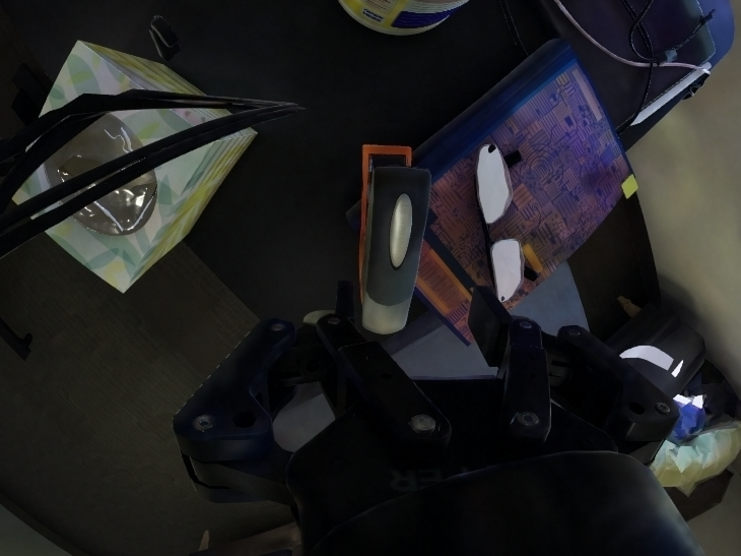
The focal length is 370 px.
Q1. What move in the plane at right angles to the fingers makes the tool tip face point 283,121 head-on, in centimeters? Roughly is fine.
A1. Left 9 centimetres, then up 9 centimetres

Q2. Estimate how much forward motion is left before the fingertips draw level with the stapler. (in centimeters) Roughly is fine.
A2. 4 centimetres

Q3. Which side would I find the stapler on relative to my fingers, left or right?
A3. Left

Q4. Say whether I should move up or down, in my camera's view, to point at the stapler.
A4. Up

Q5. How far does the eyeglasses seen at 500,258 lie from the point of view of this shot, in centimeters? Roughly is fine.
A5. 28 centimetres

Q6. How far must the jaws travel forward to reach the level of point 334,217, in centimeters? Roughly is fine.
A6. 16 centimetres

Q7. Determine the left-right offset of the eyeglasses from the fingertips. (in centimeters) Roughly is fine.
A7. Right 9 centimetres

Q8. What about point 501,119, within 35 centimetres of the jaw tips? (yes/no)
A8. Yes

